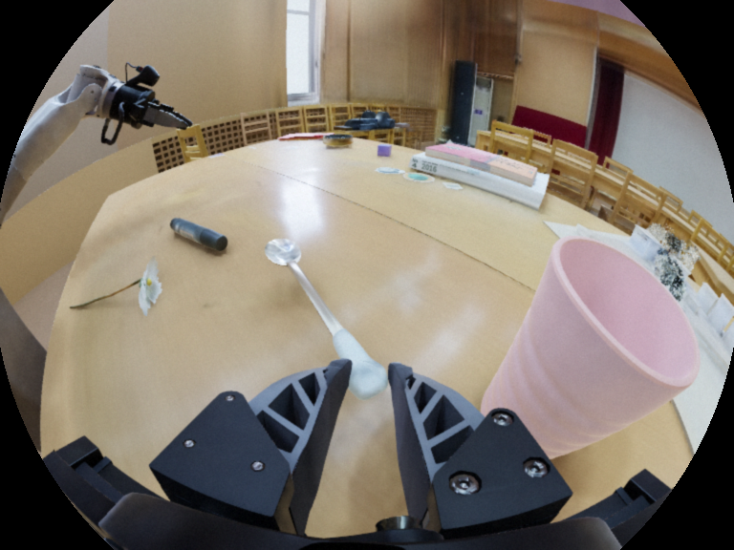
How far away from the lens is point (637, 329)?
73 mm

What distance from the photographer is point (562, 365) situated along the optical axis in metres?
0.06

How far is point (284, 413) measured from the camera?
0.231 ft

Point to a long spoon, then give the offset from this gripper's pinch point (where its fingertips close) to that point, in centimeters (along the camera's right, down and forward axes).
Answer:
[370, 379], offset (0.2, -0.1, -0.6)

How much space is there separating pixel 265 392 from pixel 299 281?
9.9 centimetres

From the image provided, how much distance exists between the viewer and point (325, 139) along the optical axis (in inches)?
27.29

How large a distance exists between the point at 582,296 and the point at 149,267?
331 millimetres

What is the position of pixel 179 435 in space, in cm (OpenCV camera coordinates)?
(-3.7, 3.2, 3.4)

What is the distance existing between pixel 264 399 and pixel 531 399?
0.305 ft

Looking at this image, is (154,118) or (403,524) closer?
(403,524)

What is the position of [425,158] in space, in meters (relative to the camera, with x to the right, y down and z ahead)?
(0.120, -0.237, 0.481)

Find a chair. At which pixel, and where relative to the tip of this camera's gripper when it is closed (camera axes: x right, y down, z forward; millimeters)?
[185,152], offset (-1041, -755, 992)

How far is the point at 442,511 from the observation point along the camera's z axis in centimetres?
2.6

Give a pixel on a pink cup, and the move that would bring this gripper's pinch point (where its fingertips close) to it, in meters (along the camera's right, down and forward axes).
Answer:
(572,358), offset (0.061, -0.024, -0.060)

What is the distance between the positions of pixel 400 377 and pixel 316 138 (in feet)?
3.09

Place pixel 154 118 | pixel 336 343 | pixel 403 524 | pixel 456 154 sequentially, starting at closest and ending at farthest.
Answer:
pixel 403 524
pixel 336 343
pixel 154 118
pixel 456 154

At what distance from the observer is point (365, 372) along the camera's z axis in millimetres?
112

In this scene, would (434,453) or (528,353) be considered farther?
(528,353)

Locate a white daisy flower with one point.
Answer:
[153, 285]

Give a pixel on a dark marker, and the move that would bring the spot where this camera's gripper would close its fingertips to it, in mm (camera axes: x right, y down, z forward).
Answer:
(185, 230), offset (-224, -104, 147)

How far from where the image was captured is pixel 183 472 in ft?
0.09

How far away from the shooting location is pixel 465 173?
0.44 meters
